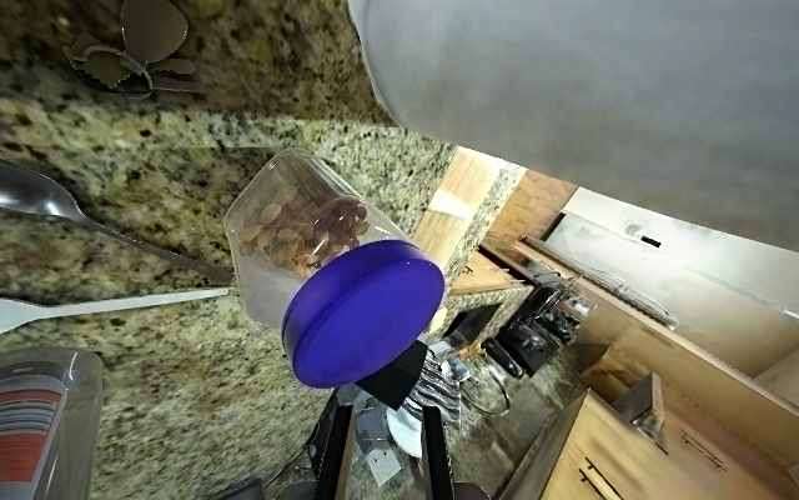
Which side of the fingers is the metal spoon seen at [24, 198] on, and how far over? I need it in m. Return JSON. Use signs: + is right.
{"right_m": -0.234}
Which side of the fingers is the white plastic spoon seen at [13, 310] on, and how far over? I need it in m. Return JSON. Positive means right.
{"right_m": -0.283}
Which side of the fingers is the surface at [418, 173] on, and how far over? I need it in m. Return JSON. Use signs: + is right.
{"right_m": 0.032}
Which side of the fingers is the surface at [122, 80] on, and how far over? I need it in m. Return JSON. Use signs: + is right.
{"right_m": -0.164}
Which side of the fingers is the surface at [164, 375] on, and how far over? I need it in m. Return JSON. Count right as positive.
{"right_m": -0.274}
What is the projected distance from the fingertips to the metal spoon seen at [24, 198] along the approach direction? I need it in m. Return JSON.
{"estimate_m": 0.068}
